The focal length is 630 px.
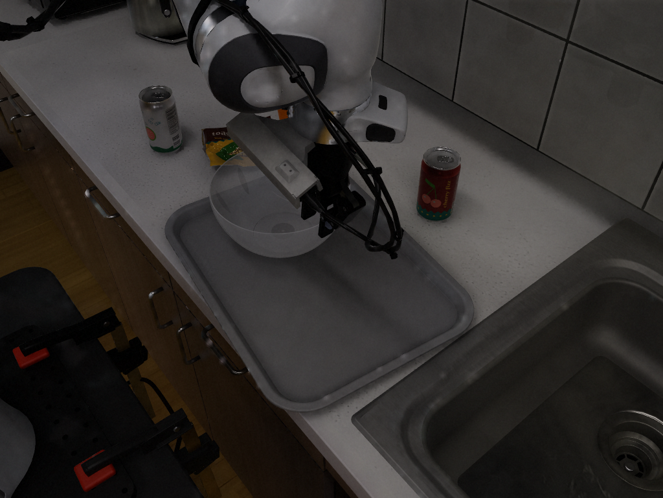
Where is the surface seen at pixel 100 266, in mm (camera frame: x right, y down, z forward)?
(-617, 46, 1689)

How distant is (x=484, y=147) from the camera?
1106 millimetres

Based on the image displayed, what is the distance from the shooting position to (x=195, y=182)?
103.9 centimetres

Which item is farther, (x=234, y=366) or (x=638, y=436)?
(x=234, y=366)

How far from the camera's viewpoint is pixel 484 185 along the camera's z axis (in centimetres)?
103.2

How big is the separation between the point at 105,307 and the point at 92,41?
865 millimetres

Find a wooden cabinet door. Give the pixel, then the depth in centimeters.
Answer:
[61,196], 167.8 centimeters

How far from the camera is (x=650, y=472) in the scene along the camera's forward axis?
2.797 feet

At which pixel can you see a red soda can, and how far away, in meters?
(430, 191), 0.924 meters

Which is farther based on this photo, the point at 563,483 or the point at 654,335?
the point at 654,335

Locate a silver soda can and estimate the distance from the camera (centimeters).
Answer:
(161, 131), 105.4 centimeters

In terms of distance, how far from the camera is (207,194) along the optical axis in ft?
3.335

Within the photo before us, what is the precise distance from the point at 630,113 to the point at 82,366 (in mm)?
843

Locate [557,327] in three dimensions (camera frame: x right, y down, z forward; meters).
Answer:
(0.311, 0.108, 0.869)

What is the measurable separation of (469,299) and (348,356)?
0.180 m

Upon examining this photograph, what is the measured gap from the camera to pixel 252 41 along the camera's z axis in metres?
0.546

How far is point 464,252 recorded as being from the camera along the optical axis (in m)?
0.922

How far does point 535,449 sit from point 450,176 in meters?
0.386

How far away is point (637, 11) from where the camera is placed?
2.790 ft

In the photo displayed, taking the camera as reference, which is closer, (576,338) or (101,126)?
(576,338)
